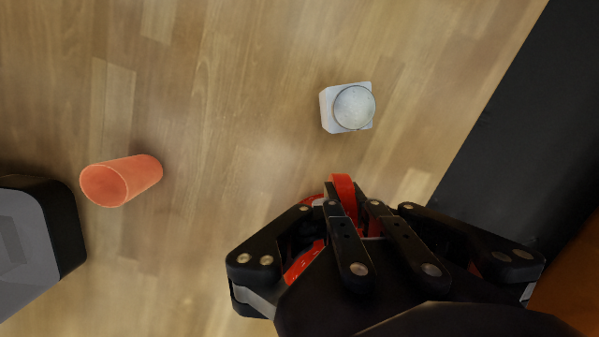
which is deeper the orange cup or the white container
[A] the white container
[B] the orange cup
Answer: B
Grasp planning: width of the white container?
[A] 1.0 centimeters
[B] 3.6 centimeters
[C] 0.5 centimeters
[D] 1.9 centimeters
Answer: B
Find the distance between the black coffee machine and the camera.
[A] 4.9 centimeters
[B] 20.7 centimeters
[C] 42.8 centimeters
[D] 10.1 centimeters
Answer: B
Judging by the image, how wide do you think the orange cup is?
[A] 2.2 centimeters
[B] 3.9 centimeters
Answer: B
